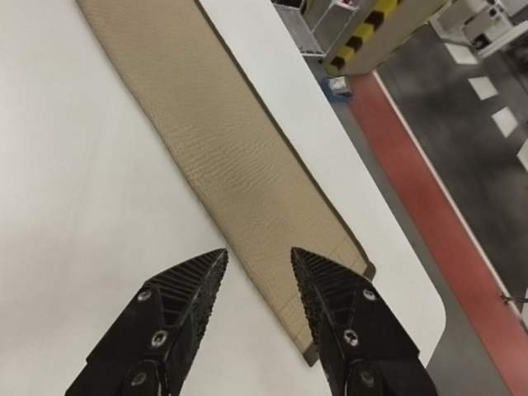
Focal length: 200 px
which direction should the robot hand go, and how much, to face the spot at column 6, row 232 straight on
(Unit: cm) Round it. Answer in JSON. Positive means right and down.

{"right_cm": -20, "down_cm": -1}

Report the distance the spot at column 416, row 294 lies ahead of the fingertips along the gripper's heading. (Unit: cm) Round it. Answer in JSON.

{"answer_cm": 14}

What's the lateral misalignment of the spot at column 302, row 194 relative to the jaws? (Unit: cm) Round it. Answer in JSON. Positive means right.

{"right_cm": 6}

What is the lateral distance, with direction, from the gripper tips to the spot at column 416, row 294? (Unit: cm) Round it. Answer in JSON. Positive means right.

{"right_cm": 25}

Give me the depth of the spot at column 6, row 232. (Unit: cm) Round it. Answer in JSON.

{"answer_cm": 15}

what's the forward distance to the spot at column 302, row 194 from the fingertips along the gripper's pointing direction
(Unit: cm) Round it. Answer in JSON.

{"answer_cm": 15}

